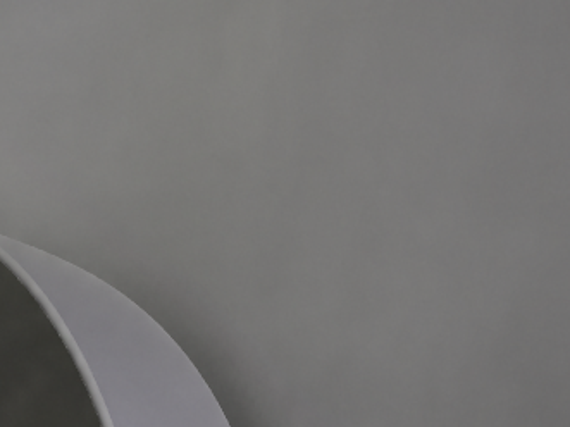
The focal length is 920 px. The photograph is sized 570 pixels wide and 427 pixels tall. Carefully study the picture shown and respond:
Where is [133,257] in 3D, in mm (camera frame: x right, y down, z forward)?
(-40, 12, 244)

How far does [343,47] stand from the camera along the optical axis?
0.22m

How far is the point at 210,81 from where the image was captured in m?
0.24

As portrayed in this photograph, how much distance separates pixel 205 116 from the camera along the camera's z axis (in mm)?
237

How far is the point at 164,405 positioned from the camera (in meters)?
0.17

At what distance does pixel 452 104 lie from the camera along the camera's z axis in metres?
0.20

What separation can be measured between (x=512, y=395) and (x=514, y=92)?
0.06 metres

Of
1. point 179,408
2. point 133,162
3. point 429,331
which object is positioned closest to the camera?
point 179,408

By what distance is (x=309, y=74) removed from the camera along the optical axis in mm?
221

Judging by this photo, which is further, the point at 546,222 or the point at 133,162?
the point at 133,162

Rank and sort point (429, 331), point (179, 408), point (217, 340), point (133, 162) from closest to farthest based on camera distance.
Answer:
point (179, 408)
point (429, 331)
point (217, 340)
point (133, 162)

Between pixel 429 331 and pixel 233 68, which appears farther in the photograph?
pixel 233 68

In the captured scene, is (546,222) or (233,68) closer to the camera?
(546,222)

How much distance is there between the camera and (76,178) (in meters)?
0.26

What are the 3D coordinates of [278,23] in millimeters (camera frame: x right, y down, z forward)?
(-2, -47, 228)

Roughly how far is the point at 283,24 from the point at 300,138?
0.03 meters

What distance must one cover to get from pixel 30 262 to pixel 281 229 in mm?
65

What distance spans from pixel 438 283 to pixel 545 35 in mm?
55

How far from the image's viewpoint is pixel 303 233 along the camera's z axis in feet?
0.71

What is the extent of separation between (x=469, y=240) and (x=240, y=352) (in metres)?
0.06

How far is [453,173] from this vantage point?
0.20m

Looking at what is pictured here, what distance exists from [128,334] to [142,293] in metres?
0.06

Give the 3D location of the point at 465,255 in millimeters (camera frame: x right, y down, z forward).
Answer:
(37, 9, 194)
